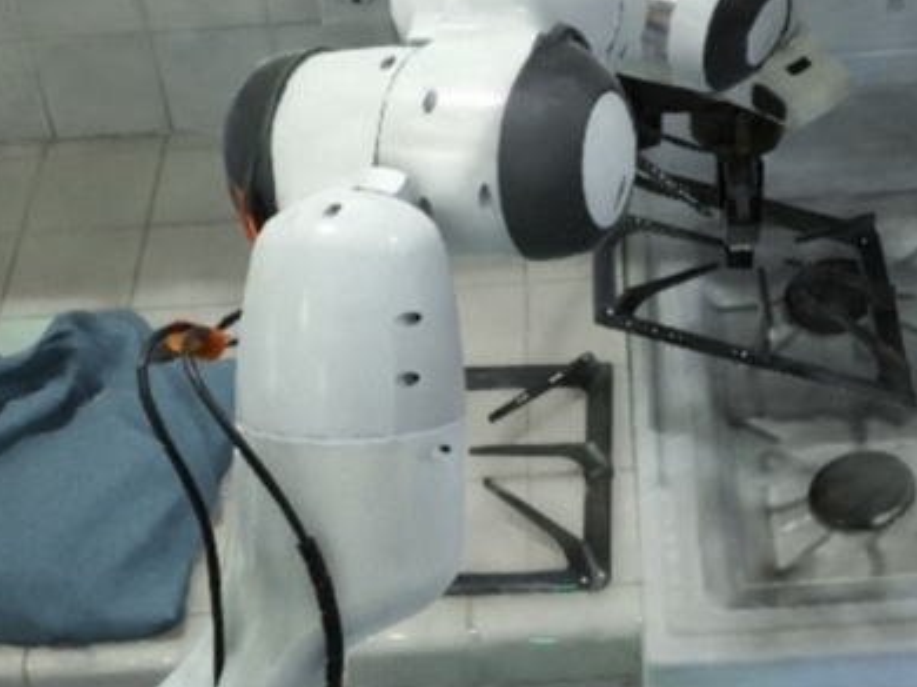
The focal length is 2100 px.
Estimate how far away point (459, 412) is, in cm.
100.9
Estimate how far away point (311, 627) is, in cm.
97.2
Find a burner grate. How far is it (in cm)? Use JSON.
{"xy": [596, 504], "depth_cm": 156.0}
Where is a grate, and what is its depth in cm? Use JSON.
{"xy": [894, 358], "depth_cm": 161.0}
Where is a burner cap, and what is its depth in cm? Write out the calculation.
Location: (878, 478)
Endpoints: (809, 490), (914, 490)
Size in pixels = 914 − 809 = 105 px
Real size ≈ 7.8 cm
Depth = focal length × real size ÷ size in pixels = 2100 × 7.8 ÷ 105 = 156.0 cm
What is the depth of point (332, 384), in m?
0.963
